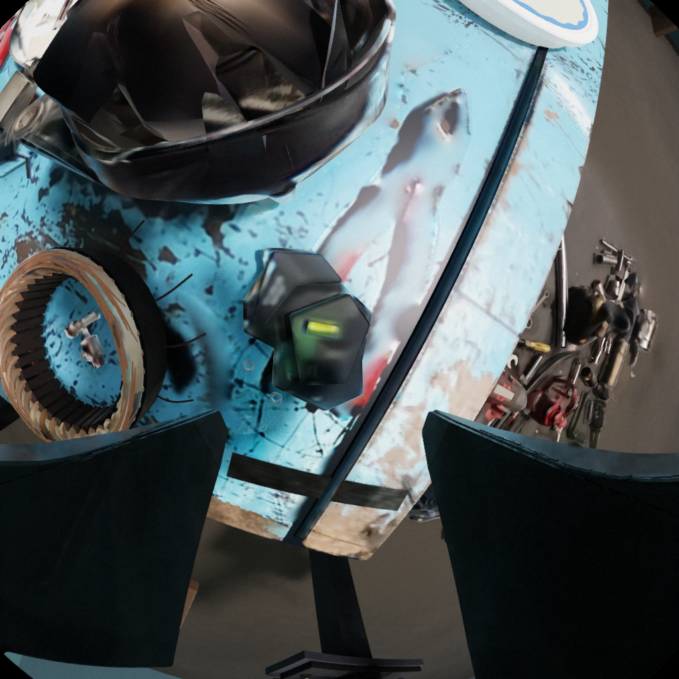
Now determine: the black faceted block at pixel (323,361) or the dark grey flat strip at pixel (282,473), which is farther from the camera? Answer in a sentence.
The dark grey flat strip is the farther one.
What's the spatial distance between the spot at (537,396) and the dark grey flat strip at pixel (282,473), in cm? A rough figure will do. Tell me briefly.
approx 64 centimetres
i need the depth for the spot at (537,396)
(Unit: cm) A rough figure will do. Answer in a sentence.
The depth is 60 centimetres.
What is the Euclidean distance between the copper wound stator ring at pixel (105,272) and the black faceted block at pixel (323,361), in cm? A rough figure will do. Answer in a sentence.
The distance is about 11 centimetres.
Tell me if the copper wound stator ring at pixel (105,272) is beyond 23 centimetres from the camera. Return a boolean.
false
